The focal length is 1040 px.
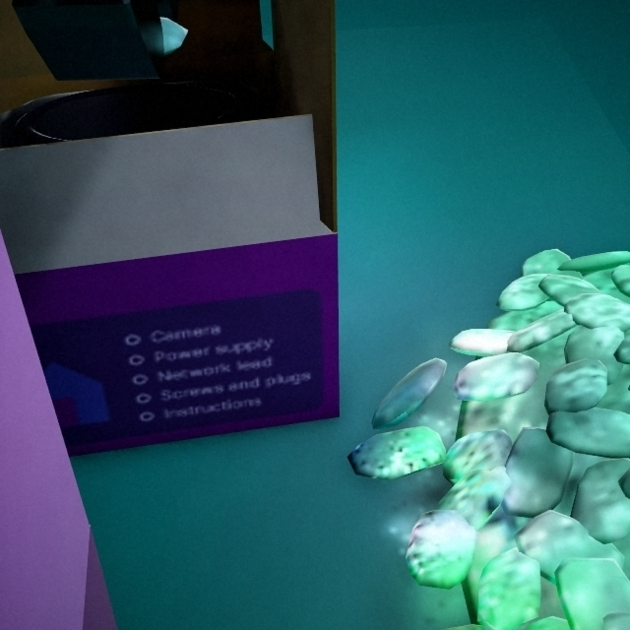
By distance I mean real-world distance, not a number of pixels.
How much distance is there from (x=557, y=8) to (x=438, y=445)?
518mm

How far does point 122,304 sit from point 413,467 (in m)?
0.155

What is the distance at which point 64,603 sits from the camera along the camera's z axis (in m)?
0.283

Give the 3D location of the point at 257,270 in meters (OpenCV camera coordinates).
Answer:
(-0.025, -0.020, 0.453)

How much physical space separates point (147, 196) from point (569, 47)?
1.666 feet

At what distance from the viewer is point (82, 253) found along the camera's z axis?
1.416 feet

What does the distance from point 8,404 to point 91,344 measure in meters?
0.220

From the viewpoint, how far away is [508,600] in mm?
419

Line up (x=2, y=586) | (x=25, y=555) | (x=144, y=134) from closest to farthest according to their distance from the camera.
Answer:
(x=2, y=586) < (x=25, y=555) < (x=144, y=134)

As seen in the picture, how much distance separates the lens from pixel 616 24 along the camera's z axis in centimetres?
85.0

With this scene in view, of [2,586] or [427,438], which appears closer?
[2,586]

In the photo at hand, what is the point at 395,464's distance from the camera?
487 mm

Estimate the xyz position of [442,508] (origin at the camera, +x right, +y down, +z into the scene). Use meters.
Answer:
(0.058, 0.089, 0.475)

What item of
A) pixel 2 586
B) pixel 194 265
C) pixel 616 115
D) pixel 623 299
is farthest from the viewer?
pixel 616 115

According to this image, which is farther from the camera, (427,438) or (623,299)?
(623,299)

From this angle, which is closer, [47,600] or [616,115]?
[47,600]

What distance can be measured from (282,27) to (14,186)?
0.182 meters

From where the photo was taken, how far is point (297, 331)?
1.575ft

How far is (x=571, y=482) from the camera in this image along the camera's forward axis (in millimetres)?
463

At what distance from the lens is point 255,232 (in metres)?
0.440

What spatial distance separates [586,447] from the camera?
453 mm

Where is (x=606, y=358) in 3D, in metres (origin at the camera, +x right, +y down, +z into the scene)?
(0.139, 0.021, 0.493)

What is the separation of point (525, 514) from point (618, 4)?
1.887ft
